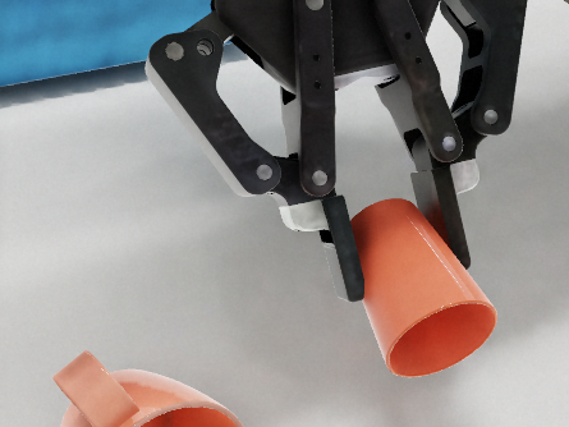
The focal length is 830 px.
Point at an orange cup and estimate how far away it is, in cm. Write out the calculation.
Location: (432, 334)
Opposite edges: (368, 318), (453, 254)
Size in pixels = √((453 - 368)² + (318 - 254)²) = 106 px
Actual size ≈ 3.6 cm
Depth = focal length · actual size / size in pixels = 830 · 3.6 / 106 = 28.2 cm
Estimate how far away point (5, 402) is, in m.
0.324
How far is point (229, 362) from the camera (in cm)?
33.7
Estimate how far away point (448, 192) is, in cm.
29.0
